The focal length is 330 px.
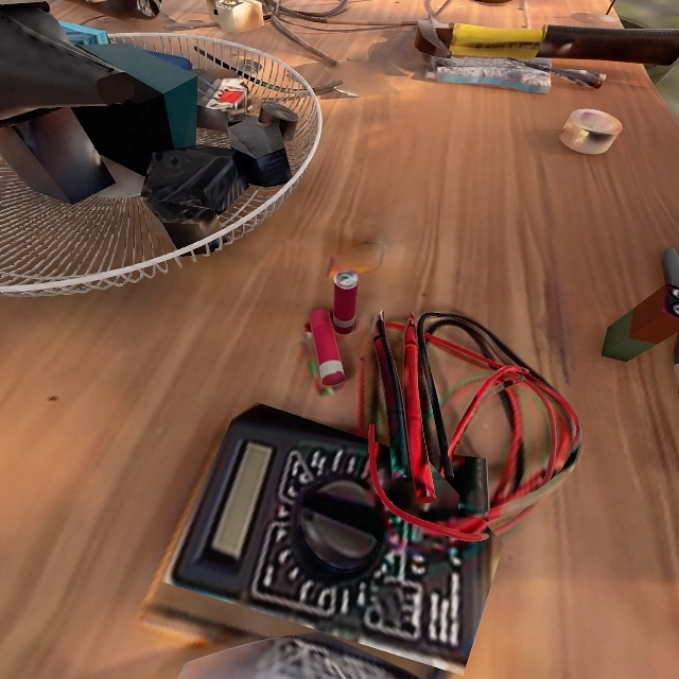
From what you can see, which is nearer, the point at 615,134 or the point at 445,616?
the point at 445,616

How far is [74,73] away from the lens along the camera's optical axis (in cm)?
14.0

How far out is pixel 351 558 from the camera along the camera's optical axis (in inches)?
5.47

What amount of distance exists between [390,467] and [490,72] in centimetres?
48.6

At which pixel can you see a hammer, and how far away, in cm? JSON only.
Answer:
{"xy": [649, 50], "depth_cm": 40.9}

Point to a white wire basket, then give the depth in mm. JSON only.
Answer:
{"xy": [119, 191], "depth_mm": 288}

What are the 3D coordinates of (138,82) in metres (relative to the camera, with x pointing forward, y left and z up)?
(0.252, 0.151, 0.194)

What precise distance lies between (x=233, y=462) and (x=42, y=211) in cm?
27.6

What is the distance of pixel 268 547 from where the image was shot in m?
0.14

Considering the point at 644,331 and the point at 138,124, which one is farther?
the point at 138,124

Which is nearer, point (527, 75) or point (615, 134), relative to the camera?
point (615, 134)

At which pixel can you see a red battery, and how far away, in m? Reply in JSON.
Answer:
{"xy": [321, 335], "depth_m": 0.210}

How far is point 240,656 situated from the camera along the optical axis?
126 mm

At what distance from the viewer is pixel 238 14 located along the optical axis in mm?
463

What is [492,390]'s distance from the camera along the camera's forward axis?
204 millimetres

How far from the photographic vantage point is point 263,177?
10.90 inches

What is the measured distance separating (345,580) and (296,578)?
20 mm

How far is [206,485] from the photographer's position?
0.512 ft

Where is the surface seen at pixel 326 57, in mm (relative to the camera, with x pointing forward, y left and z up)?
(434, 17, 366)

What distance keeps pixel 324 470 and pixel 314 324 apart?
92 mm
